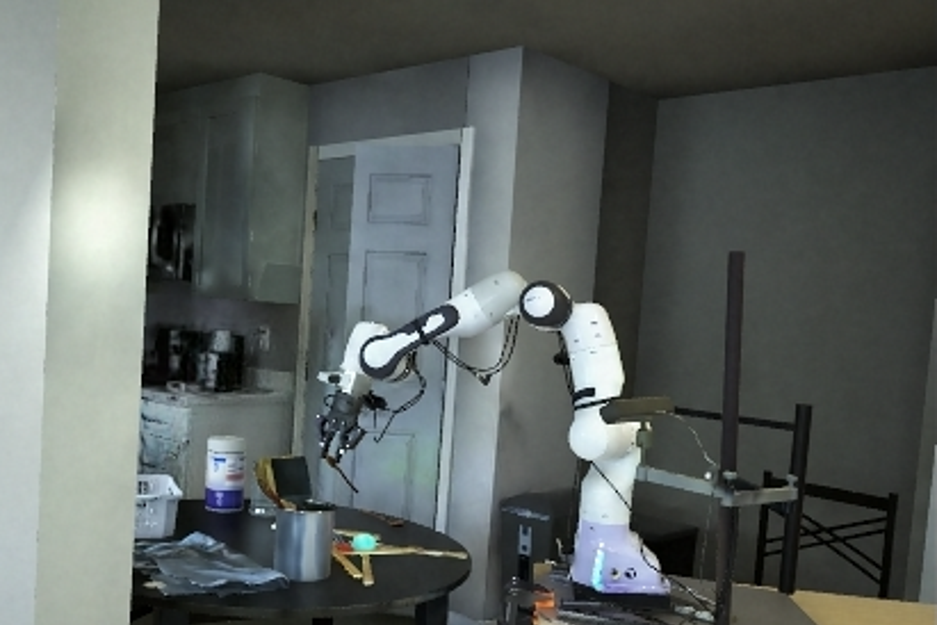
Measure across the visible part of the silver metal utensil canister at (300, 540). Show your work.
Actual size ≈ 12.7 cm
Endpoints: (275, 540), (332, 540)
Size in pixels = 332 - 275 = 57 px
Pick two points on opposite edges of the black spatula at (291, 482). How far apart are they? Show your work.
Actual size ≈ 10.0 cm
Endpoints: (288, 458), (295, 503)
Size in pixels = √((295 - 288)² + (503 - 458)²) = 46 px
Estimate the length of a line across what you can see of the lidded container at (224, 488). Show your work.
Actual size ≈ 17.6 cm
Endpoints: (223, 512), (226, 452)
Size in pixels = √((226 - 223)² + (512 - 452)²) = 60 px
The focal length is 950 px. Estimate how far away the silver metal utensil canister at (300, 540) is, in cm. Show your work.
Depth = focal length · actual size / size in pixels = 950 · 12.7 / 57 = 211.7 cm
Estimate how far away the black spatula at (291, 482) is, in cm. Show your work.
Depth = focal length · actual size / size in pixels = 950 · 10.0 / 46 = 206.5 cm
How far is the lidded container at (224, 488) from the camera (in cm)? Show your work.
Depth = focal length · actual size / size in pixels = 950 · 17.6 / 60 = 278.7 cm
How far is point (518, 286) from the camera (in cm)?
218.3
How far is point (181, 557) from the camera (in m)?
2.132
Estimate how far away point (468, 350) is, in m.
3.966
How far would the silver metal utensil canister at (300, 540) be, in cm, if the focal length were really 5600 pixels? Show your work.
Depth = focal length · actual size / size in pixels = 5600 · 12.7 / 57 = 1247.7 cm
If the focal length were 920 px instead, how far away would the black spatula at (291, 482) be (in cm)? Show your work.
Depth = focal length · actual size / size in pixels = 920 · 10.0 / 46 = 200.0 cm
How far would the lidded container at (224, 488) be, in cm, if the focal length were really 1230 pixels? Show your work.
Depth = focal length · actual size / size in pixels = 1230 · 17.6 / 60 = 360.8 cm
